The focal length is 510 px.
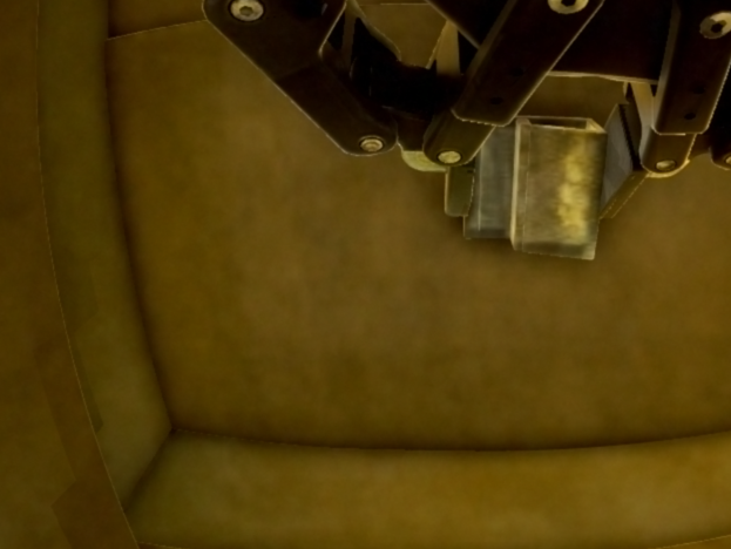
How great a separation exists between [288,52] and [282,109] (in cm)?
10.3

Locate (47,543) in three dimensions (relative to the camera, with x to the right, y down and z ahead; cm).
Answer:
(-8.7, 6.8, 10.5)

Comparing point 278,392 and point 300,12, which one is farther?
point 278,392

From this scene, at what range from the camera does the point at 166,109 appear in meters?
0.186

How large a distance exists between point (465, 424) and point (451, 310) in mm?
55

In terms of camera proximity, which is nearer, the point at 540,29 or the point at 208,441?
the point at 540,29

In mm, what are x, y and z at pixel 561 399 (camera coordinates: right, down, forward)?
(83, 54, 204)

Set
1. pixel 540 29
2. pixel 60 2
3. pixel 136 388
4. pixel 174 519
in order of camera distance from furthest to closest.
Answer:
pixel 136 388
pixel 174 519
pixel 60 2
pixel 540 29

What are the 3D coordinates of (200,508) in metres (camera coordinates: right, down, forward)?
(-0.070, 0.093, 0.187)

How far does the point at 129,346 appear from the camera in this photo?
0.676 feet

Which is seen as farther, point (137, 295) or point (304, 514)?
point (137, 295)

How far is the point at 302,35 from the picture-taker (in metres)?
0.078

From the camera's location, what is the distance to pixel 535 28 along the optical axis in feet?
0.220

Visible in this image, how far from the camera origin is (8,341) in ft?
0.332

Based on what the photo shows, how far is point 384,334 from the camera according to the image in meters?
0.205

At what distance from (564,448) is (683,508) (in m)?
0.064

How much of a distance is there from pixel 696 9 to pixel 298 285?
0.554 ft

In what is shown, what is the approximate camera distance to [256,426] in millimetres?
229

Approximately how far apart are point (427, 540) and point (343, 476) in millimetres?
51

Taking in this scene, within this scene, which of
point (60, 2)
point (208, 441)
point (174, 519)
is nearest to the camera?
point (60, 2)

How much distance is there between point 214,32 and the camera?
174 mm

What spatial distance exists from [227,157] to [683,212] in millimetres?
178

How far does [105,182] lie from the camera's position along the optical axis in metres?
0.189
